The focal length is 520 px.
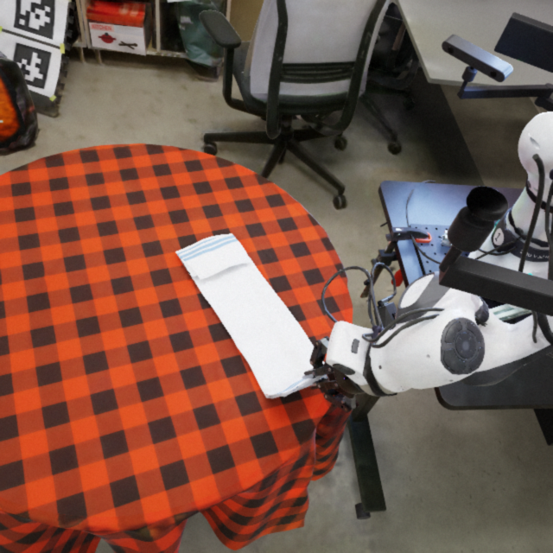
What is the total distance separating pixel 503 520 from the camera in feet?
5.400

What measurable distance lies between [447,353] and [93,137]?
7.255 feet

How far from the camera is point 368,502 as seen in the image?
1540mm

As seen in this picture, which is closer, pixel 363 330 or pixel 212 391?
pixel 363 330

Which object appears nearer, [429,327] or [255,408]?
[429,327]

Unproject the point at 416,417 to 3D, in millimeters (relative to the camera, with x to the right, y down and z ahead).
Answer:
(485, 491, 1814)

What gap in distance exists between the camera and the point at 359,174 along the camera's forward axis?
100.73 inches

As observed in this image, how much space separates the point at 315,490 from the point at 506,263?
0.961 m

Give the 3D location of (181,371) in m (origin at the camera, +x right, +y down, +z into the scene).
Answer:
(-0.180, 0.180, 0.982)

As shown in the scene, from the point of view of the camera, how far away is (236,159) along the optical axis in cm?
248.5

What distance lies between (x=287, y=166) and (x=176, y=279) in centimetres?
152.5

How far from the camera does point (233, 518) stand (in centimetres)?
101.7

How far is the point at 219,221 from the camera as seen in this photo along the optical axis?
122.6 cm

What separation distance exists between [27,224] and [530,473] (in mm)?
1716

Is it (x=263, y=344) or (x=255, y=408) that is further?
(x=263, y=344)

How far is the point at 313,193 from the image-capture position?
2.422 meters

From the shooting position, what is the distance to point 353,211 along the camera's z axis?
2393mm
